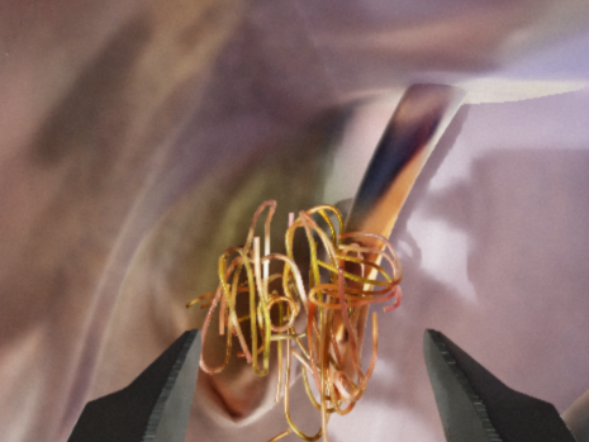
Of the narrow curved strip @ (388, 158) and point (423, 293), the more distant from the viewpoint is point (423, 293).
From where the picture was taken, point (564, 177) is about 156mm away.
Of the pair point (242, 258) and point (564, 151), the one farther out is point (242, 258).
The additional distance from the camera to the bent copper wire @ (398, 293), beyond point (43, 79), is 112mm.
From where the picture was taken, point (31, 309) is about 113mm away.
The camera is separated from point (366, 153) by 244mm.
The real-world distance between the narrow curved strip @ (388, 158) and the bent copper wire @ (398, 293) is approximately 52mm.
